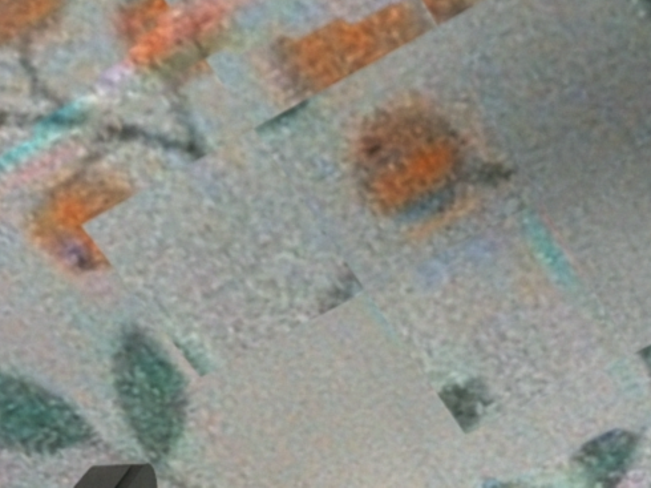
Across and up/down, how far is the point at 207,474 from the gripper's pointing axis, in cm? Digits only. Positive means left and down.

(5.6, 3.3)

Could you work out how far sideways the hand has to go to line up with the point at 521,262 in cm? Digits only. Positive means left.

-1.0

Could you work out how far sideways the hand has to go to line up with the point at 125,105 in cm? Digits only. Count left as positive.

6.4

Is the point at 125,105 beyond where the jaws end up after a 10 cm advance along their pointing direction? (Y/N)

N

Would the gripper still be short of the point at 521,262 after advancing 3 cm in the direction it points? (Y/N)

Y

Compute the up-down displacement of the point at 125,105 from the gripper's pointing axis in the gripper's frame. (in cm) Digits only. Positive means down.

-4.7

